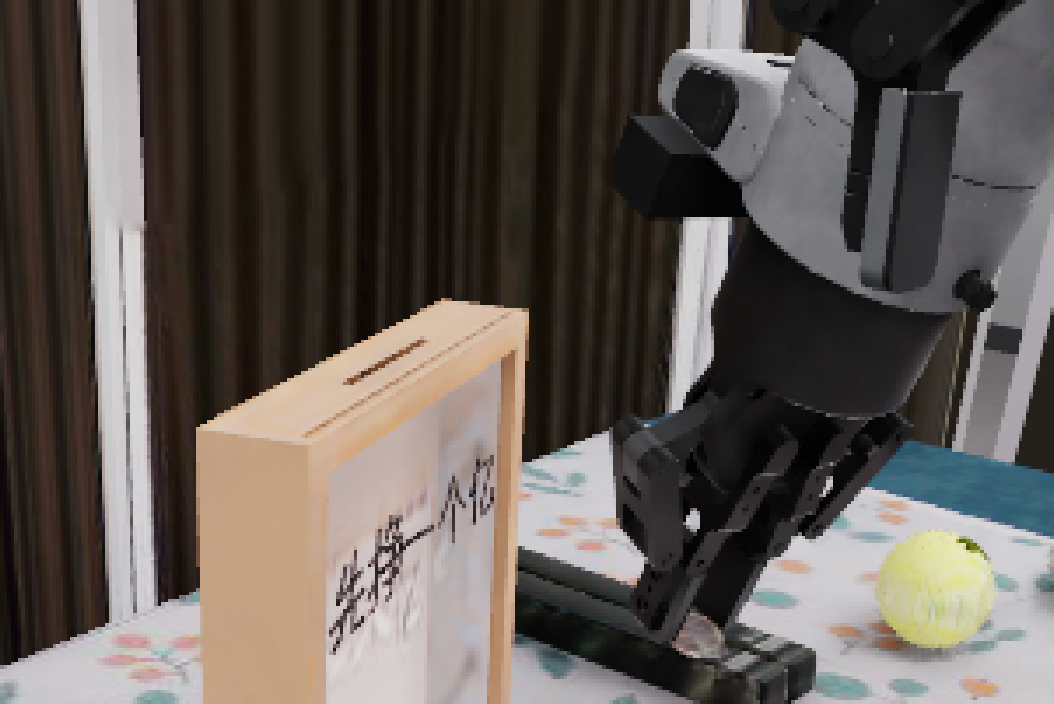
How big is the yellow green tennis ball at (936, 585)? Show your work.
Actual span ≈ 6.8 cm
Opposite edges: (936, 529), (936, 647)
Span in pixels = 647 − 529 = 118 px
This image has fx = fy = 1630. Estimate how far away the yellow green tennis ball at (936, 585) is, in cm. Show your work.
Depth = focal length × actual span / span in pixels = 1630 × 6.8 / 118 = 93.9 cm
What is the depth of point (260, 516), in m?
0.527
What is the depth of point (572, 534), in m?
1.094
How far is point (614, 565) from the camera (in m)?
1.046
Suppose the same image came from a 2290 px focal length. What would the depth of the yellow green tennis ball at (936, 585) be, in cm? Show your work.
Depth = focal length × actual span / span in pixels = 2290 × 6.8 / 118 = 132.0 cm
